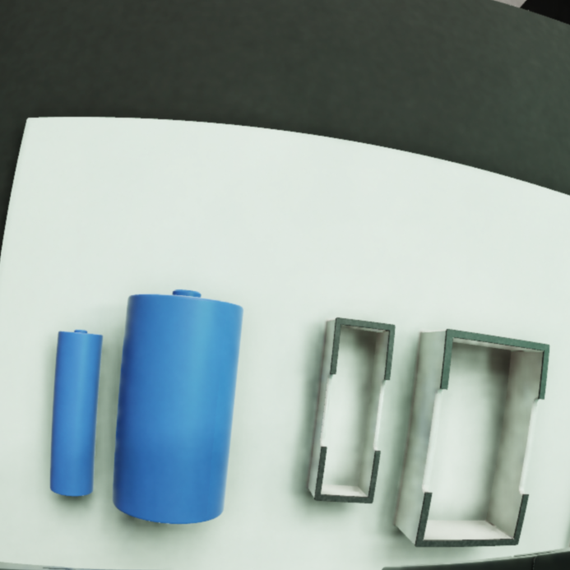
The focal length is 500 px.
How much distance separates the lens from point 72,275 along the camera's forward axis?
0.491 ft

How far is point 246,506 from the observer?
147mm

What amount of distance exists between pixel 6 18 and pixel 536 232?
22.5 centimetres

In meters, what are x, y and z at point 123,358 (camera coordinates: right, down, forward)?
(-0.043, 0.019, 0.126)

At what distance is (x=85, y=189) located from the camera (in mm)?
154

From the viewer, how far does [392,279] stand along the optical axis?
0.16 metres

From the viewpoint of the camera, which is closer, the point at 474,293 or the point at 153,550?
the point at 153,550

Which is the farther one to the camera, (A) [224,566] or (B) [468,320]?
(B) [468,320]

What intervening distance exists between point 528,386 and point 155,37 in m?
0.18

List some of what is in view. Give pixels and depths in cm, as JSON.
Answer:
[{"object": "thin blue cylinder", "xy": [69, 386], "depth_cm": 13.2}, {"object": "large blue cylinder", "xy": [168, 382], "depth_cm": 11.8}]

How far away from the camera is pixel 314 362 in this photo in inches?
6.11

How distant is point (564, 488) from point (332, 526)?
0.10 metres

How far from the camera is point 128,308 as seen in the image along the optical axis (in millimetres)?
127

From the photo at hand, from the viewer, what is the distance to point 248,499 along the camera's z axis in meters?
0.15

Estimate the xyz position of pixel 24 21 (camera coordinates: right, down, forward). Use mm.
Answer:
(-101, -113, 166)

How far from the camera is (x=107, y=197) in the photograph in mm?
154

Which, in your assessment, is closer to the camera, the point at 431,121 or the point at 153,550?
the point at 153,550

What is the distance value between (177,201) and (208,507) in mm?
94
